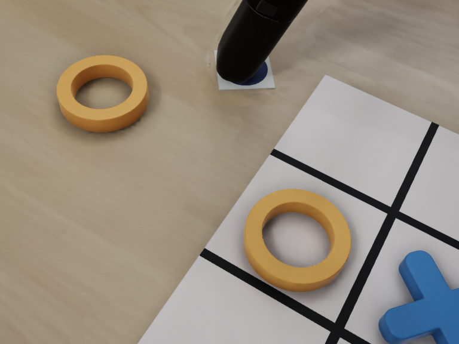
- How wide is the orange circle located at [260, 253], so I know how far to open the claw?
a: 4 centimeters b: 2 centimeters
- a
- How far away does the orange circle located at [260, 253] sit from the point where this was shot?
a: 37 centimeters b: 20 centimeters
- b
